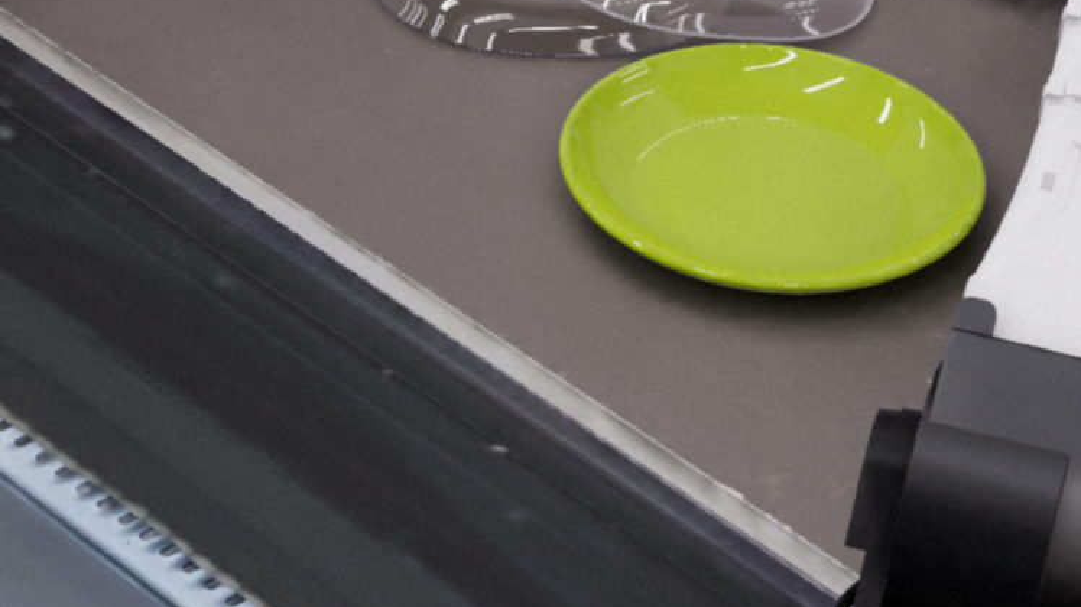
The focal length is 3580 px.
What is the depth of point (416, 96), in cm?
132.1
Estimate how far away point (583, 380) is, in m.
1.193
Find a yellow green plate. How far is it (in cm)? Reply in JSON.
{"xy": [873, 152], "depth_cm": 131.7}
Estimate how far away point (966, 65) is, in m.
1.385
